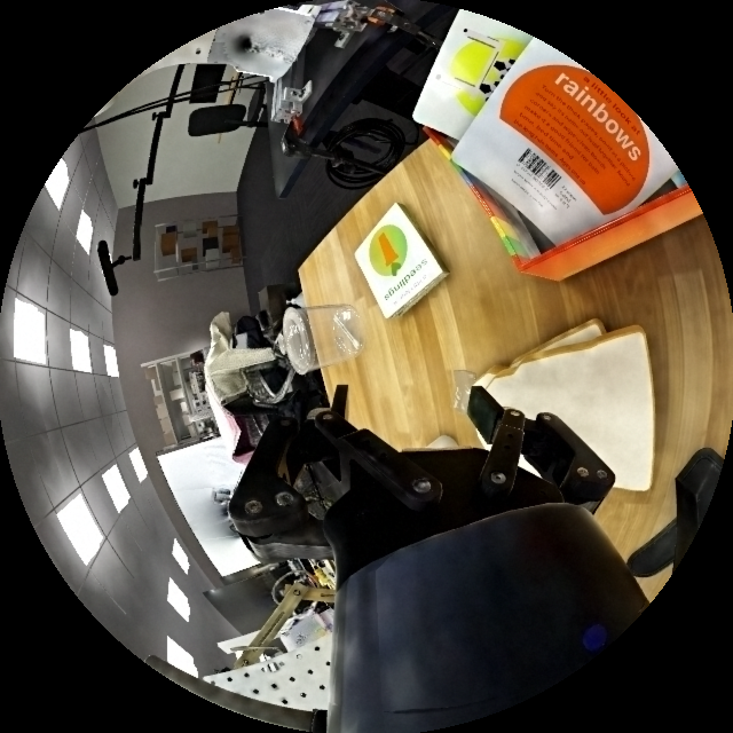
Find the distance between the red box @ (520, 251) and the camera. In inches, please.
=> about 3.8 inches
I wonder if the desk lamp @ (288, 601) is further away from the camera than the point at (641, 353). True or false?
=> true
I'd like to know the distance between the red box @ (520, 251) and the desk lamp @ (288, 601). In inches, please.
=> about 24.4 inches
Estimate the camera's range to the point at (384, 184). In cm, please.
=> about 25.5 centimetres
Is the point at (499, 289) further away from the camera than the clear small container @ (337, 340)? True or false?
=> false
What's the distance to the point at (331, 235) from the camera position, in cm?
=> about 37.2 centimetres
